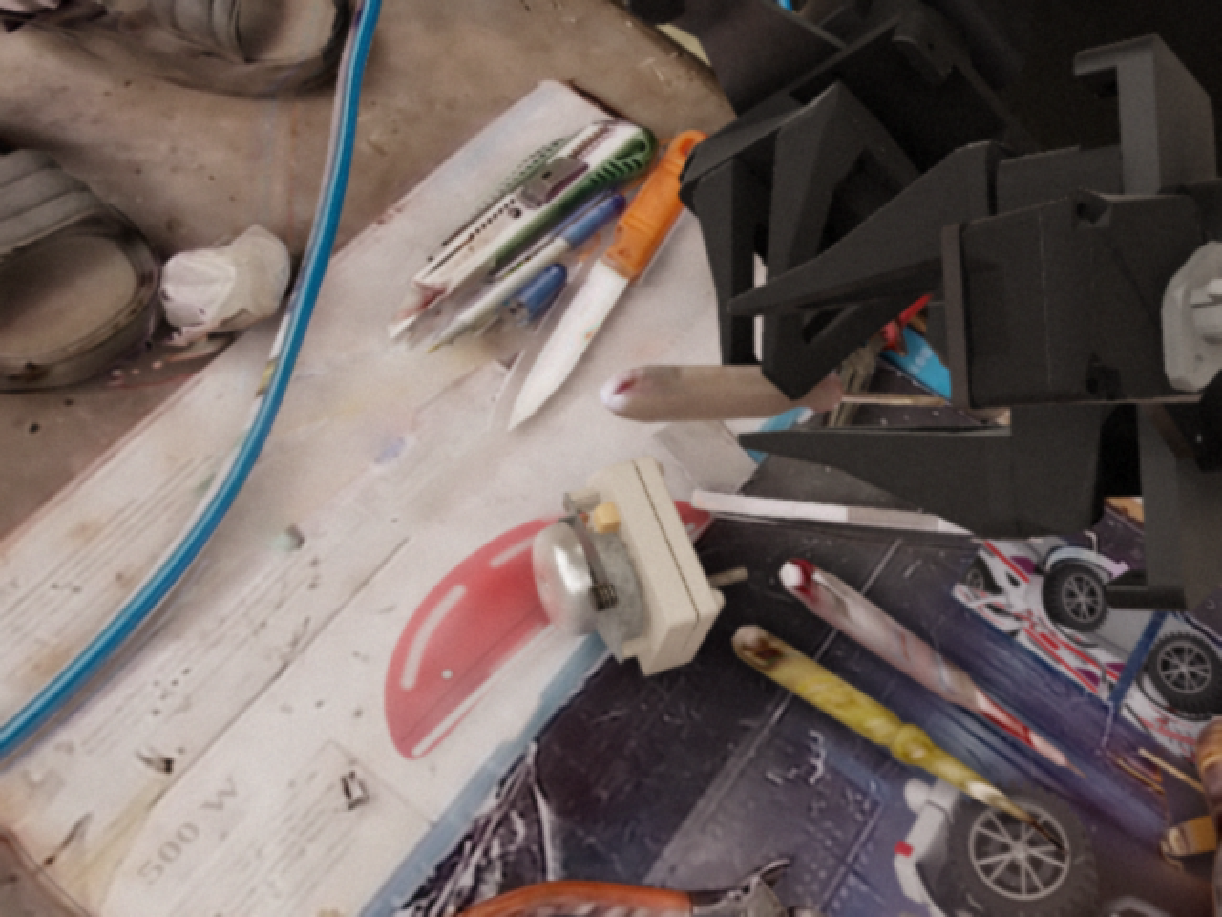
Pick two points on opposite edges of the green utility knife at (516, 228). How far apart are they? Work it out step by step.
Real size ≈ 3.2 cm
Edge pixels: (494, 193), (532, 252)
Size in the image = √((532 − 494)² + (252 − 193)²) = 70 px
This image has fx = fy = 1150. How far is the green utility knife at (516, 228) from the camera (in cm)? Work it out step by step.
Depth = focal length × real size ÷ size in the image = 1150 × 3.2 ÷ 70 = 52.6 cm
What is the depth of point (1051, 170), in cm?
20.7
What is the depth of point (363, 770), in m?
0.41
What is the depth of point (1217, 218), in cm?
20.2
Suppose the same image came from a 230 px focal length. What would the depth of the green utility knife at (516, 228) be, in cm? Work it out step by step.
Depth = focal length × real size ÷ size in the image = 230 × 3.2 ÷ 70 = 10.5 cm
